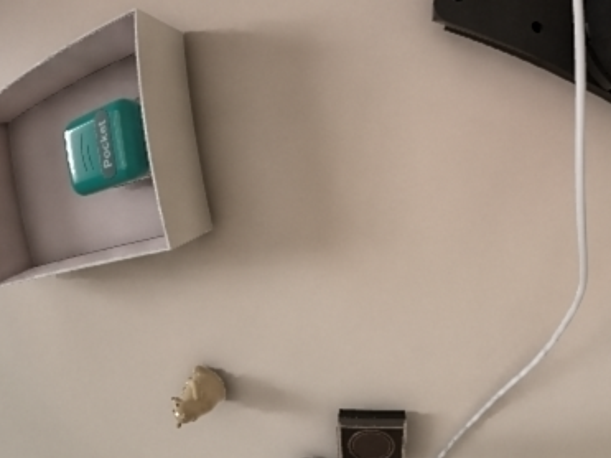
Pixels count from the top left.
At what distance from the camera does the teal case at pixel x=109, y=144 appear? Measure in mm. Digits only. 169
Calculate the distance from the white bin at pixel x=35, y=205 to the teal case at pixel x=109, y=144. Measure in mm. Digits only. 123
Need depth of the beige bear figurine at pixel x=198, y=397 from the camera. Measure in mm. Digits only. 205
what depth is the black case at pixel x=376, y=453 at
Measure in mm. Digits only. 204
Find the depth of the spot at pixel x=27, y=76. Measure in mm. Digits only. 173
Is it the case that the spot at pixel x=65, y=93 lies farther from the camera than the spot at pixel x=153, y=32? Yes.
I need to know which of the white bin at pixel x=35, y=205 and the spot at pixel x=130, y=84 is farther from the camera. white bin at pixel x=35, y=205
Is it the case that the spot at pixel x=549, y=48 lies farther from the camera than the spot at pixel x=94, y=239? No.
